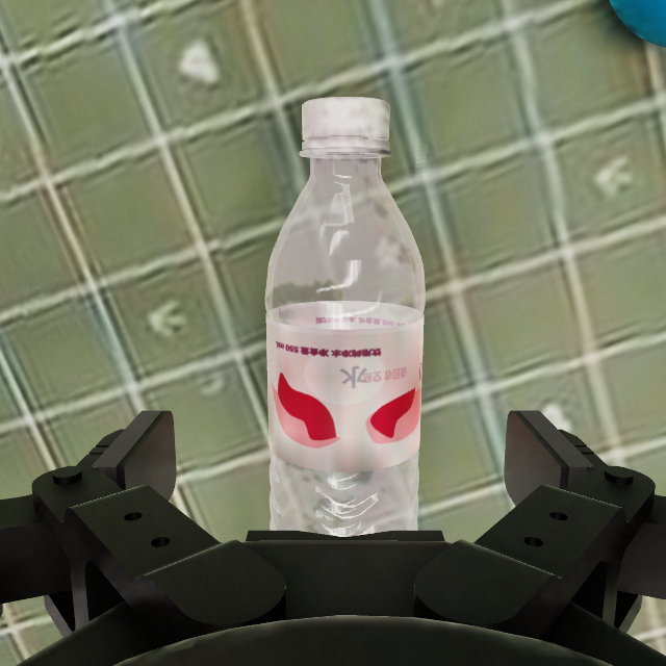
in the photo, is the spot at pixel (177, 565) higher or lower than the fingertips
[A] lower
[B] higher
A
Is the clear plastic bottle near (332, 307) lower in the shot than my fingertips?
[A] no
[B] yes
A
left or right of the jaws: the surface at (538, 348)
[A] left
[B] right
B
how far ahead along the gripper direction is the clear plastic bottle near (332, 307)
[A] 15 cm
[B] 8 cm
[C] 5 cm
C
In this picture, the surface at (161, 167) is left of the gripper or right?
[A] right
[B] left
B
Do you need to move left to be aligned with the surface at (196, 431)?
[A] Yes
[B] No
A
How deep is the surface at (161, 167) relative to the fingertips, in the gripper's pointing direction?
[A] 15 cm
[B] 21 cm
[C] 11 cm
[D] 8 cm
C
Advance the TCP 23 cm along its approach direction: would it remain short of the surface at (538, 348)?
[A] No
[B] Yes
A
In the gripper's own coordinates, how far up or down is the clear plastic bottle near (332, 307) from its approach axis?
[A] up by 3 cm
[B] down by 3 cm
A
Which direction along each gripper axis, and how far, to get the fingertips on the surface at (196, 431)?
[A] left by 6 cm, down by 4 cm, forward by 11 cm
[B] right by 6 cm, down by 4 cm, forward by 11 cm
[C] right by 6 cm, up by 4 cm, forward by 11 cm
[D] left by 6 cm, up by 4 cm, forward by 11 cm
A
